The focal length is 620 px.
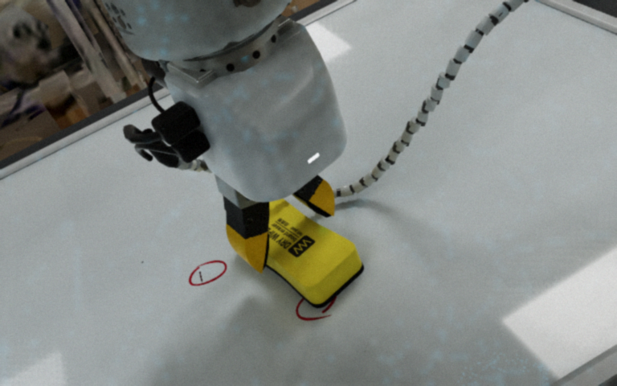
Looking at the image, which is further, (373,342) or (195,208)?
(195,208)

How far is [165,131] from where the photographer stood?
1.056 feet

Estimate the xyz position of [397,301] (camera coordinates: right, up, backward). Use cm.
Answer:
(6.3, -7.7, -43.7)

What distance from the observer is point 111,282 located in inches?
21.59

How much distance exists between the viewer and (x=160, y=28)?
0.285 metres

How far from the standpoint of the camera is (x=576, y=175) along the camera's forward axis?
18.57 inches

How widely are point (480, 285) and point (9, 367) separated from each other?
38.3 centimetres

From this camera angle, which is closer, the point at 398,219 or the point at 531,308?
the point at 531,308

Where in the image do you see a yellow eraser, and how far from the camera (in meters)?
[303,268], 0.455 meters

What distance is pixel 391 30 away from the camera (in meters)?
0.724

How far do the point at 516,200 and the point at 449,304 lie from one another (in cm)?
10.6

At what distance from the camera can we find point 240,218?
43.0 centimetres

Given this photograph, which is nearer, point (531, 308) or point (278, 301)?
point (531, 308)

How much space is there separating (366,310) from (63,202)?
1.280 feet

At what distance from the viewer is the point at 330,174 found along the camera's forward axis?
56.5 cm

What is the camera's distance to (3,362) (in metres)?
0.516

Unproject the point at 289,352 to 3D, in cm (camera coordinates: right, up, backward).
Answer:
(-1.3, -11.2, -43.4)

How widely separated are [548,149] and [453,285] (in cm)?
15.2
